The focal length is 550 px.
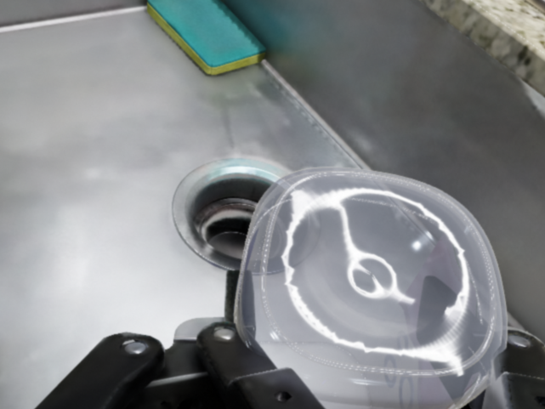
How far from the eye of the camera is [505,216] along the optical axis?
37.5 cm

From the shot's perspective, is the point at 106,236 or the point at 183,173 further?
the point at 183,173

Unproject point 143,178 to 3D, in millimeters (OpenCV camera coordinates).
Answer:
(-99, -20, 418)

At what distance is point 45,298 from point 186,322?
0.238 metres

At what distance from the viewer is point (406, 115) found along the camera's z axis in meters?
0.418

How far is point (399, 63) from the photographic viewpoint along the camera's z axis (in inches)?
16.06

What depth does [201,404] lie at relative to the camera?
11.3 cm

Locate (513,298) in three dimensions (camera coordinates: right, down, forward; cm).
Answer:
(17.1, 6.7, 39.0)

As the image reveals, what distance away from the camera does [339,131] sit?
0.486 meters

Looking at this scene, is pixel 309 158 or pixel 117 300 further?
pixel 309 158

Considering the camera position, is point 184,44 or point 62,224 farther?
point 184,44

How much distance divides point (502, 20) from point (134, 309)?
0.284 meters

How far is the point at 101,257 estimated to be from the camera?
0.364 metres

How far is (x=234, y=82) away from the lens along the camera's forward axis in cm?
51.8

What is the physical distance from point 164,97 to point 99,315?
22.0cm

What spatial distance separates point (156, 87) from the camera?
1.607 feet

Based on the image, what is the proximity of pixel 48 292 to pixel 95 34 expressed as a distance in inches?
11.11
